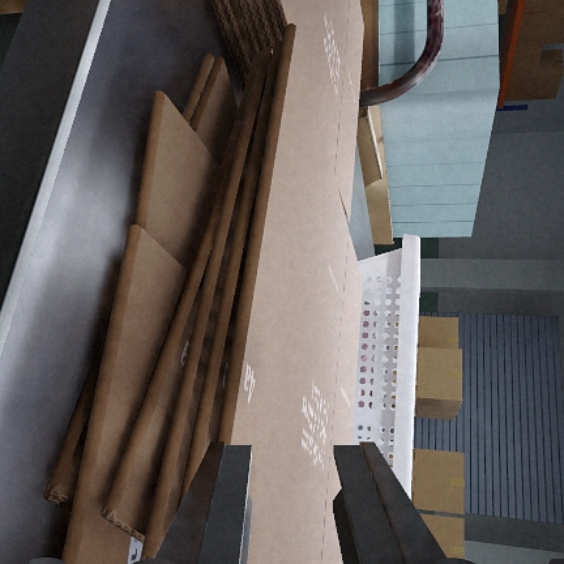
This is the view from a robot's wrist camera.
Aligning with the point at 255,248. Lateral correction? Vertical correction? 13mm left, 61mm up
Must the jaws be moved left so they line up with the point at 50,521? True or false? true
What side-to-side motion aligns the claw with the point at 247,421? 16mm left
By how much should the gripper move forward to bring its tips level with the point at 247,421? 60mm
